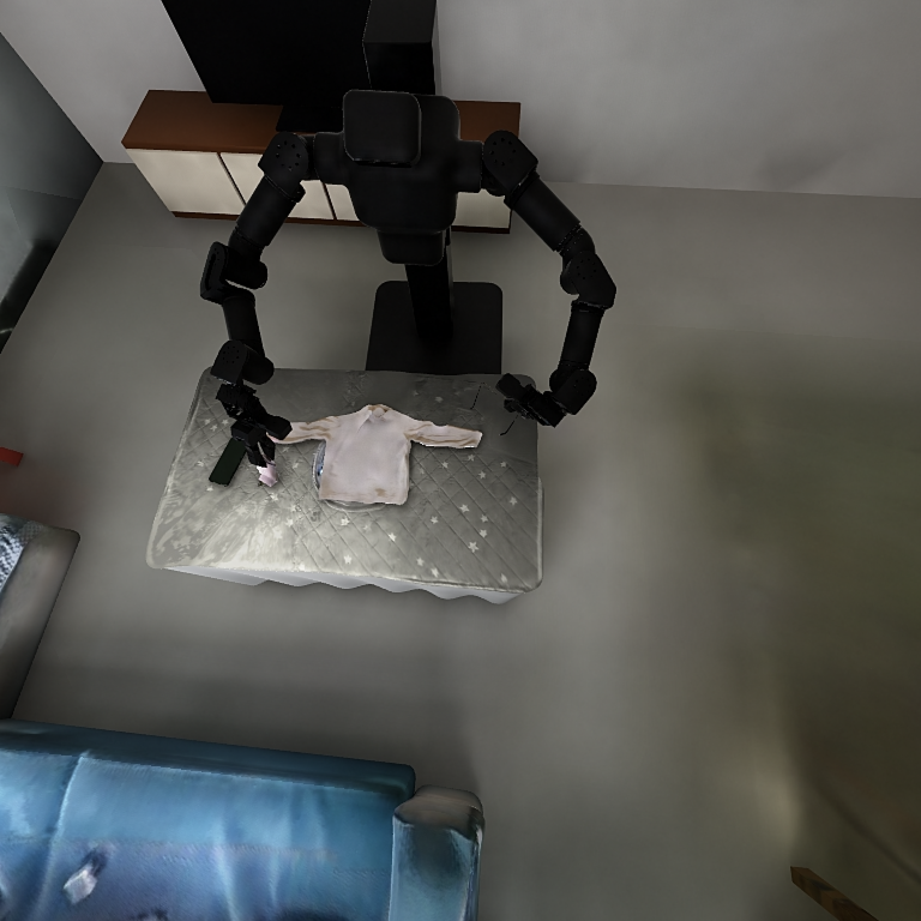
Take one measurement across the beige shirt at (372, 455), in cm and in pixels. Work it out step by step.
Real size ~ 32.4 cm
Endpoints: (371, 503), (375, 405)
Apparent size = sqrt((375 - 371)**2 + (503 - 405)**2) = 98 px
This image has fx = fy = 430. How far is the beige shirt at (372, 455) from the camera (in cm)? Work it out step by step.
Depth = focal length * real size / apparent size = 430 * 32.4 / 98 = 142.2 cm
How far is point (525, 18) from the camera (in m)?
1.940
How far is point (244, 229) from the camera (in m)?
1.057
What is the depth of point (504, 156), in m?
0.930
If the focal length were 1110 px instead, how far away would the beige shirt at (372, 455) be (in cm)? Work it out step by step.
Depth = focal length * real size / apparent size = 1110 * 32.4 / 98 = 367.0 cm
